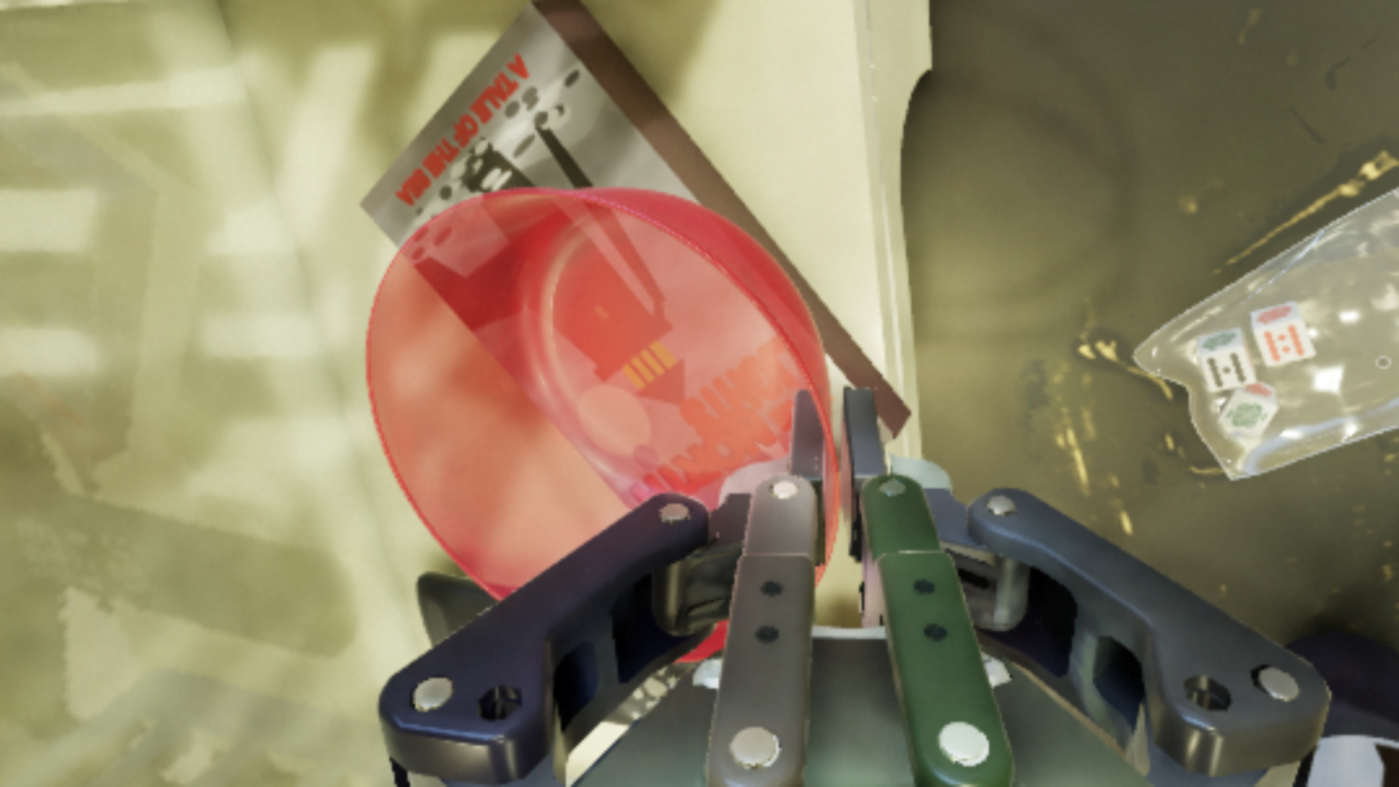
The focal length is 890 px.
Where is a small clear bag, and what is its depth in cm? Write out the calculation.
Position in the image: (1286, 372)
Edge pixels: (1295, 244), (1394, 428)
Span in pixels = √((1394 - 1295)² + (428 - 244)²) = 209 px
Actual span ≈ 7.6 cm
Depth = focal length · actual span / span in pixels = 890 · 7.6 / 209 = 32.4 cm
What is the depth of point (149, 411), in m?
0.321
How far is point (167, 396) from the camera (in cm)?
32.7
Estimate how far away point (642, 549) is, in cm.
14.6
